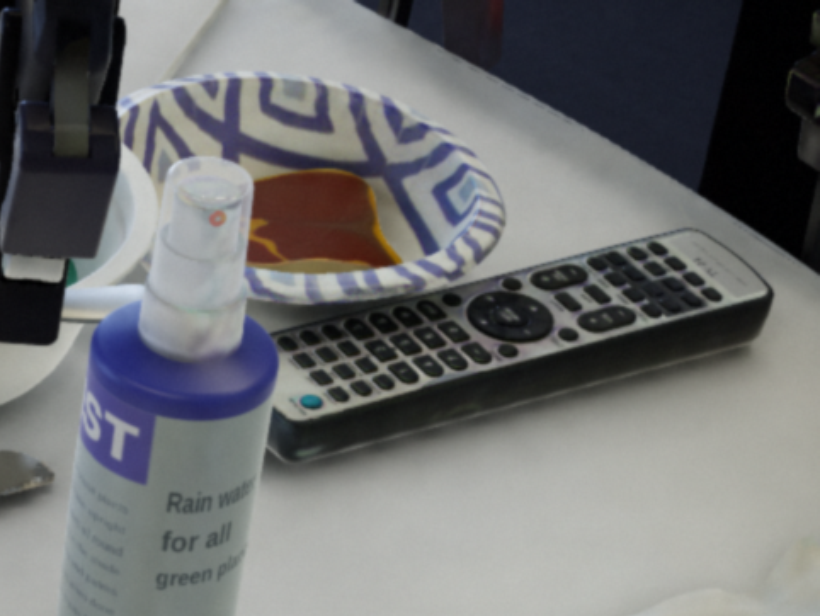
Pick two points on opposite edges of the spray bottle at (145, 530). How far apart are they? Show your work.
True span ≈ 5.0 cm
Opposite edges: (66, 519), (248, 545)
Apparent span = √((248 - 66)² + (545 - 519)²) = 184 px
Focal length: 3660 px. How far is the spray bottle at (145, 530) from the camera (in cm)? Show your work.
Distance = focal length × true span / apparent span = 3660 × 5.0 / 184 = 99.5 cm
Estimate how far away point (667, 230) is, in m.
1.340
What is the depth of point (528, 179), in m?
1.357
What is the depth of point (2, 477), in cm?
114.4
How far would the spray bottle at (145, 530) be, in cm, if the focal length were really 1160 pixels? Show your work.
Distance = focal length × true span / apparent span = 1160 × 5.0 / 184 = 31.5 cm
